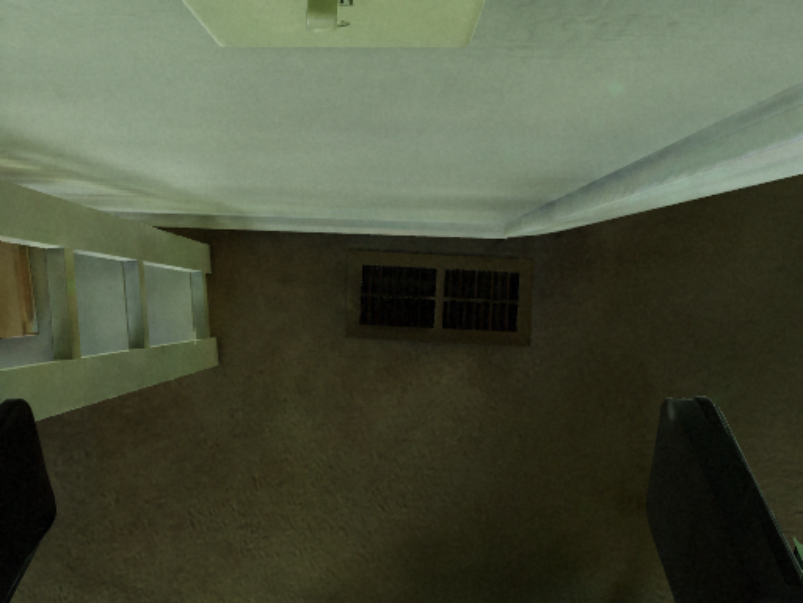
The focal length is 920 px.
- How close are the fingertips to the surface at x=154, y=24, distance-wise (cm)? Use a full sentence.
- From the end effector fingertips to the surface at x=154, y=24 it is 18.4 cm.
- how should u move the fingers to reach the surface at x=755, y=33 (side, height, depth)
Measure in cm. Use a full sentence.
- To bring the fingertips to the surface at x=755, y=33, the gripper must move 11.0 cm to the right, 1.2 cm up and 15.6 cm forward.
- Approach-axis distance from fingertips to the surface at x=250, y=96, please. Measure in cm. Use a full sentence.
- The axial distance from the jaws to the surface at x=250, y=96 is 27.2 cm.
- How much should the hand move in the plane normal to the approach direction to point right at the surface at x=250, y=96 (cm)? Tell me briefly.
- You'd move 5.8 cm to the left and 4.5 cm down.
